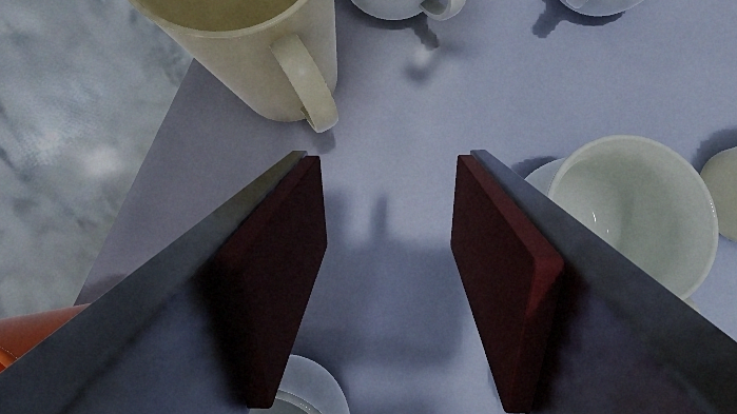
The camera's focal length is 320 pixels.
### What move in the plane at right angles to the fingers makes the tool tip face the point at column 20, row 317 head-on? Answer in centimeters.
13.8 cm to the left; 5.9 cm down

### What move in the plane at right angles to the fingers makes the tool tip face the point at column 312, row 371 head-on? Answer in centimeters.
3.9 cm to the left; 12.0 cm down

### remaining TCP advance to the point at column 312, row 371? Answer in centimeters.
roughly 5.2 cm

### Along the approach axis, how far is the point at column 20, row 317 ahead of the jaws? Answer in centimeters.
roughly 2.2 cm

